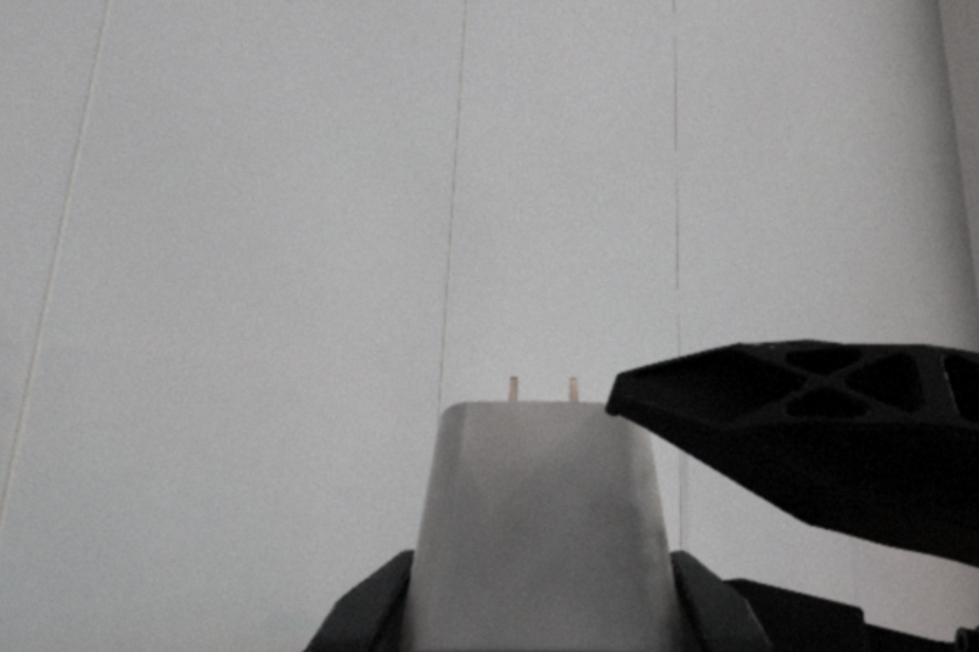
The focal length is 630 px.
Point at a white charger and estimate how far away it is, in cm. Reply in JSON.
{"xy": [539, 506], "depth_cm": 9.9}
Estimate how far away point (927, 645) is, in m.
0.131
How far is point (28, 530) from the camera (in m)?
0.589
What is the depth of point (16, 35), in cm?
65.2
